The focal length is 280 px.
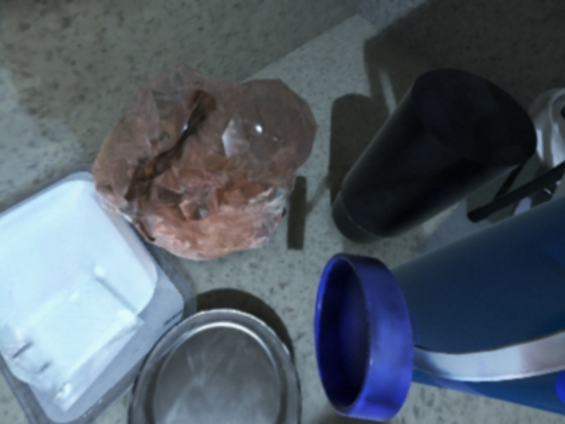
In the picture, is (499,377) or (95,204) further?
(95,204)

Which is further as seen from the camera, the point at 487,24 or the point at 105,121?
the point at 487,24

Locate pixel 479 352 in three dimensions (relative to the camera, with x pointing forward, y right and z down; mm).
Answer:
(101, 62, 44)

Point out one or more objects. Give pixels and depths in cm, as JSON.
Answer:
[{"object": "black tapered container", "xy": [412, 171], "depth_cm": 20.3}, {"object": "pink-orange plastic bag", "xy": [200, 176], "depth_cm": 20.0}]

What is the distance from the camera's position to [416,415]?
0.923 feet

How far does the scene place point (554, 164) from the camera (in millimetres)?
309

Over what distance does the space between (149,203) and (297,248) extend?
16.7cm

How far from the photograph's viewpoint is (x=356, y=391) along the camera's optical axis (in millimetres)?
143

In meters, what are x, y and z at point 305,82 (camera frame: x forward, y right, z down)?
(0.433, 0.033, -0.210)

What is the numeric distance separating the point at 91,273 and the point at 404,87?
514 millimetres

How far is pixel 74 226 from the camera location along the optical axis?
0.872 feet

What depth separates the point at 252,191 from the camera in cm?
21.8

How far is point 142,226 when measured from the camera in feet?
0.803

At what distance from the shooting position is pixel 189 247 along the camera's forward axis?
25.3cm

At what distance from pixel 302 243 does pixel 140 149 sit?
0.198 metres

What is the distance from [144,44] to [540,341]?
0.327 metres

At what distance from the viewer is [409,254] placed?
346 millimetres

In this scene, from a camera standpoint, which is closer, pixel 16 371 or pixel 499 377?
pixel 499 377
